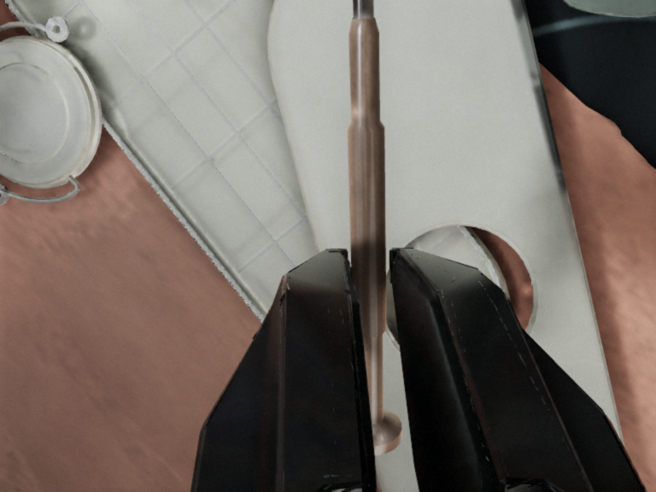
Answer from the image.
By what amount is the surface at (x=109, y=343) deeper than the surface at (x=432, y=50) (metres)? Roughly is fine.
By about 0.03 metres.
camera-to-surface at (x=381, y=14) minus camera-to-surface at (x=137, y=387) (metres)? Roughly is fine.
I'd say -0.03 metres.
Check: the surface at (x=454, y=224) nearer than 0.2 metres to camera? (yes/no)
Yes.
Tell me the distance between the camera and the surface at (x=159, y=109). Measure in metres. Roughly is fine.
I'd say 0.17 metres.
